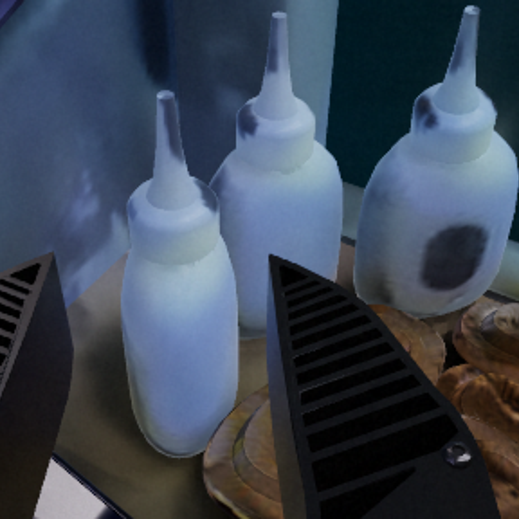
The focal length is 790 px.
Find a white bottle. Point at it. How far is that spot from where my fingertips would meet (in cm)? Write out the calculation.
Where the fingertips would meet: at (167, 307), depth ≈ 14.1 cm
White bottle: at (181, 359), depth ≈ 18.7 cm
Ahead = object depth - fingertip depth = 18.7 - 14.1 = 4.6 cm
Right of the fingertips ≈ -0.1 cm
Down from the fingertips ≈ 1.5 cm
Straight-line distance = √(ahead² + right² + down²) = √(4.6² + (-0.1)² + 1.5²) = 4.8 cm
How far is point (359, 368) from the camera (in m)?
0.11
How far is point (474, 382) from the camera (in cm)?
22.2
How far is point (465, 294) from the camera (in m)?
0.25
